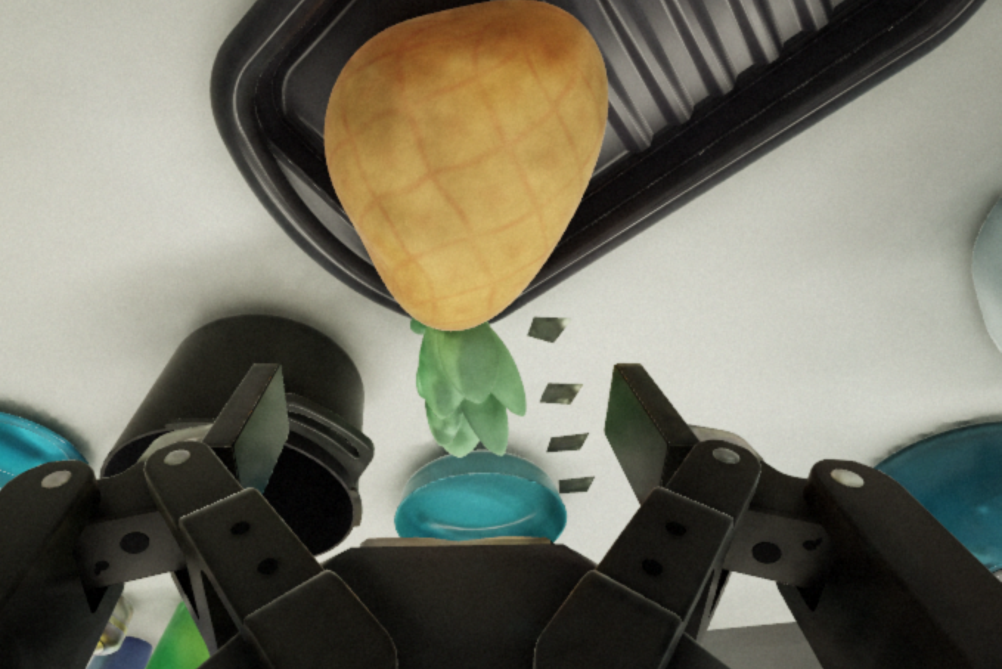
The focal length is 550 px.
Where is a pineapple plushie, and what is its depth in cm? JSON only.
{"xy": [478, 89], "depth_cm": 14.4}
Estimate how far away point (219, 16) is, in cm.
20.0
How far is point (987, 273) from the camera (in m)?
0.25
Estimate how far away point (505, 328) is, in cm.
29.5
